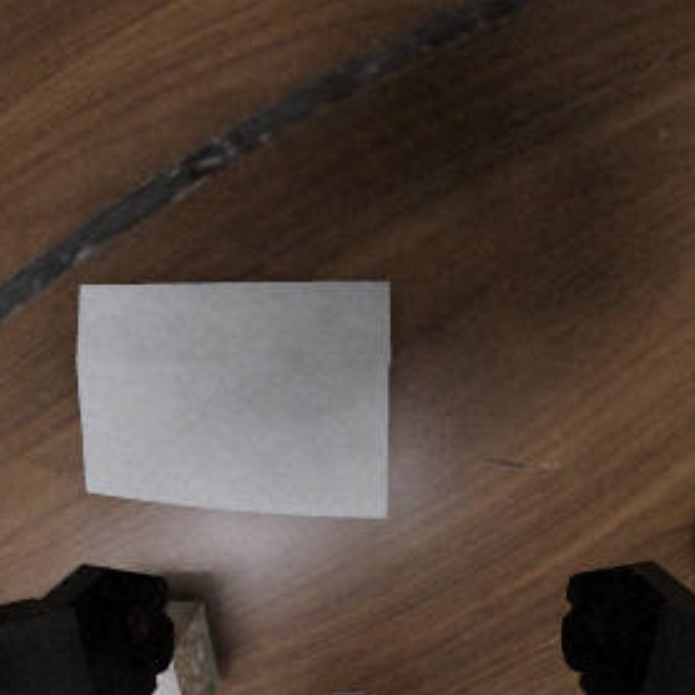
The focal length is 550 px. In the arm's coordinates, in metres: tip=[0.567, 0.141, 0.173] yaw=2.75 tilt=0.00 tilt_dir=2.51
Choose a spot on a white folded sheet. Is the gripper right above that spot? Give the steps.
White folded sheet: at (303, 459)
Where the gripper would land: (363, 429)
Gap right in the image ~ -0.028 m
Gap up in the image ~ -0.014 m
Image right, in the arm's axes = (cos(yaw), sin(yaw)) = (cos(2.75), sin(2.75)) = (-0.924, 0.382)
Image up, in the arm's axes = (-sin(yaw), cos(yaw)) = (-0.382, -0.924)
Move = gap right * image right + gap up * image up = -0.028 * (-0.924, 0.382) + (-0.014) * (-0.382, -0.924) = (0.031, 0.002) m
Goal = tip + move = (0.567, 0.141) + (0.031, 0.002) = (0.598, 0.143) m
Length of the move = sqrt(0.031**2 + 0.002**2) = 0.031 m
Lined up (within 0.02 m)? 0.031 >= 0.02, so no
